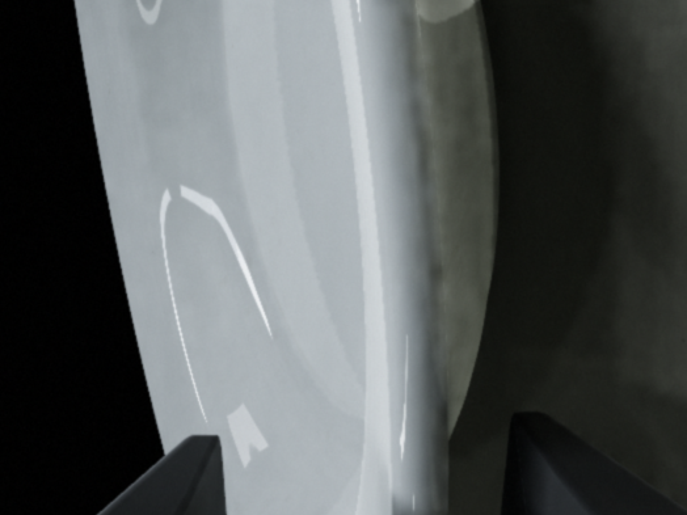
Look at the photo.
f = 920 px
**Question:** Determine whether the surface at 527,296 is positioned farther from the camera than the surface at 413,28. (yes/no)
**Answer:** Yes.

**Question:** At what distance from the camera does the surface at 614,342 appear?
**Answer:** 10.4 cm.

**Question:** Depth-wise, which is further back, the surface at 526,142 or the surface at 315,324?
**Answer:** The surface at 315,324.

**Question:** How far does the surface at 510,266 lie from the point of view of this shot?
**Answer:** 12.3 cm.

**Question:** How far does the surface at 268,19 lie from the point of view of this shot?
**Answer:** 17.4 cm.

